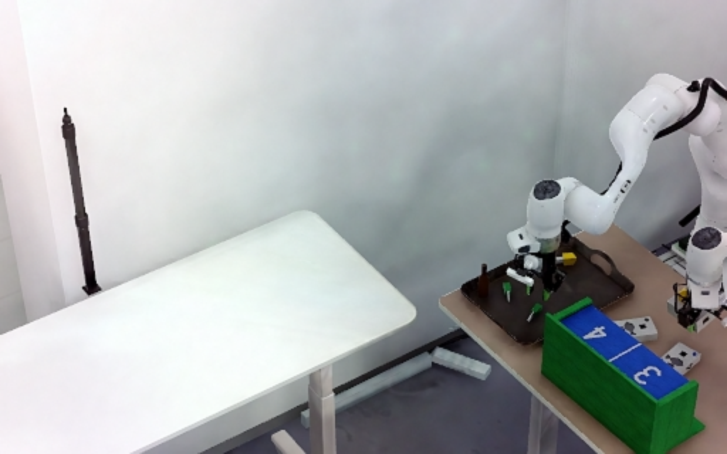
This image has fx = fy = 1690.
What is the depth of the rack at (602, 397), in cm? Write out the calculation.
True size: about 44.2 cm
Edges: (545, 323), (691, 436)
Apparent size = sqrt((691 - 545)^2 + (436 - 323)^2) = 185 px
Depth = focal length * true size / apparent size = 1690 * 44.2 / 185 = 403.8 cm
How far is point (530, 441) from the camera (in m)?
4.90
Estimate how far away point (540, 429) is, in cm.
482.4
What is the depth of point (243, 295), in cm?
450.9
